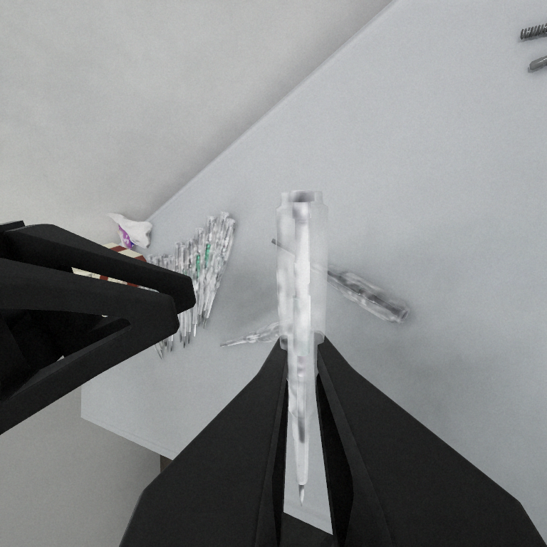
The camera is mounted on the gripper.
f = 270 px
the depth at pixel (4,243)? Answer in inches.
about 4.4 inches
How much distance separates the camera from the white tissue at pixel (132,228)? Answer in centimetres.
about 46.7 centimetres
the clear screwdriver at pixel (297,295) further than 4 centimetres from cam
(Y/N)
Y
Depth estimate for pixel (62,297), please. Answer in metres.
about 0.085 metres
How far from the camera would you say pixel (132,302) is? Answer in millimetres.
about 91 millimetres
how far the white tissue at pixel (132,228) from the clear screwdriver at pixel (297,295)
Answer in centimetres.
about 46.8 centimetres
